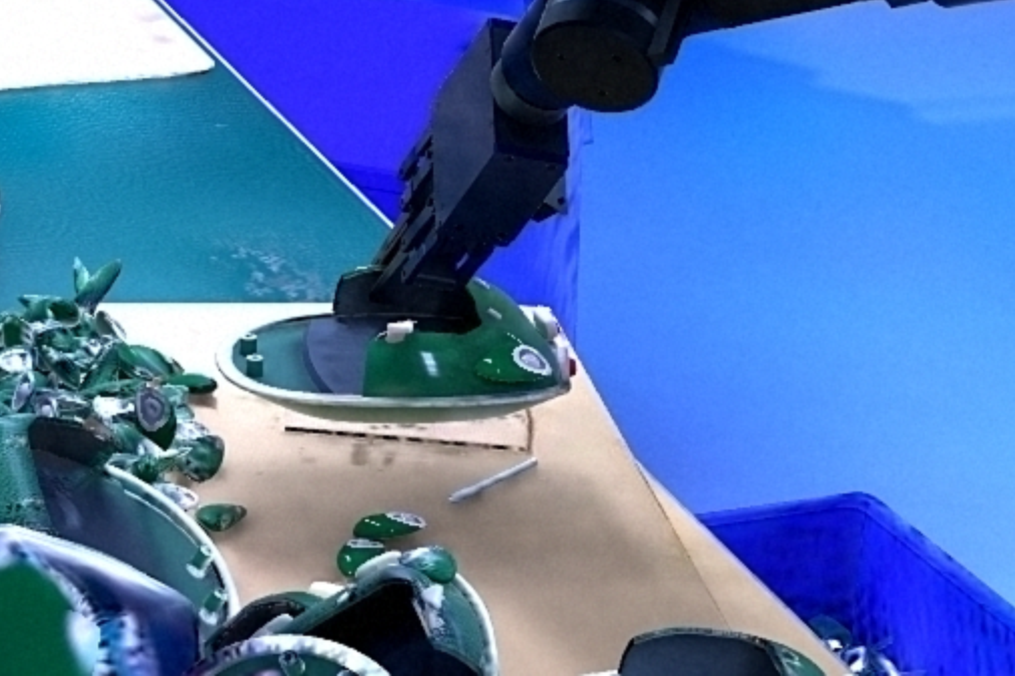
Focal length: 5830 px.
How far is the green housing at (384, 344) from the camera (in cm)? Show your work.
True span: about 17.5 cm
Edge pixels: (218, 344), (557, 344)
Apparent span = 557 - 218 = 339 px
Depth = focal length * true span / apparent span = 5830 * 17.5 / 339 = 301.0 cm
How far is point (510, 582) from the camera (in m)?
2.933
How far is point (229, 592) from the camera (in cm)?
287.6
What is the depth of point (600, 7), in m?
2.716
